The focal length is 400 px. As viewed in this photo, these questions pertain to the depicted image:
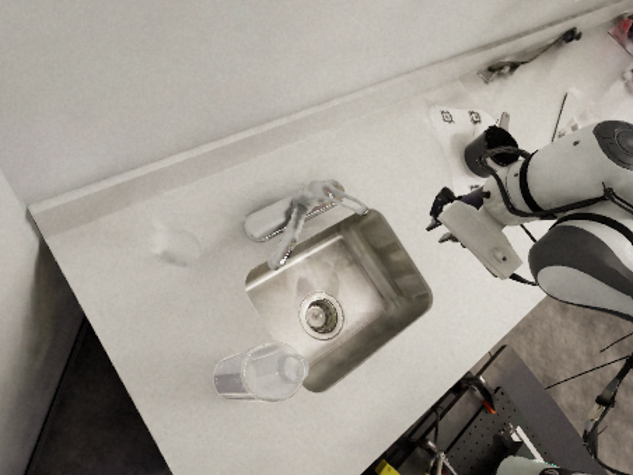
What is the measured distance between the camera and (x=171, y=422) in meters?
0.581

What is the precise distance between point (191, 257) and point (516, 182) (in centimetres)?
52.0

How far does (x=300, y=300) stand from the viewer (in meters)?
0.921

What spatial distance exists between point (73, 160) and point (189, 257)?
0.843ft

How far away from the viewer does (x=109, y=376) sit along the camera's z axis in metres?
1.281

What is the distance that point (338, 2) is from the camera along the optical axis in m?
0.555

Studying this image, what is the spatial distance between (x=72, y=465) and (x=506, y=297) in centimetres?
137.6

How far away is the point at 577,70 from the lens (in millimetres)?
1546

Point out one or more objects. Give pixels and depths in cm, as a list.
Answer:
- clear water bottle (244, 369): 46.0 cm
- chrome tap spout (276, 255): 60.2 cm
- tap base plate (262, 219): 77.0 cm
- sink drain strainer (317, 320): 95.5 cm
- chrome tap handle (314, 191): 73.8 cm

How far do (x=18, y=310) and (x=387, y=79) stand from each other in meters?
0.862

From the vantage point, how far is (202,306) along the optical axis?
0.669 m

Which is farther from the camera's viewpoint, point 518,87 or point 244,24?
point 518,87

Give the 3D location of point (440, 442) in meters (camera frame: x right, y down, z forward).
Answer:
(0.287, 0.487, 0.939)

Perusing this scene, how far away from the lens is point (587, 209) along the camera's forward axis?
527 millimetres

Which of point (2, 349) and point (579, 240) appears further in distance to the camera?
point (2, 349)

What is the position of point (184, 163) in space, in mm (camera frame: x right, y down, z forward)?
(-227, -124, 658)

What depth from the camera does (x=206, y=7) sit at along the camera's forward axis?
0.417 metres

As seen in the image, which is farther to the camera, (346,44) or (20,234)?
(346,44)
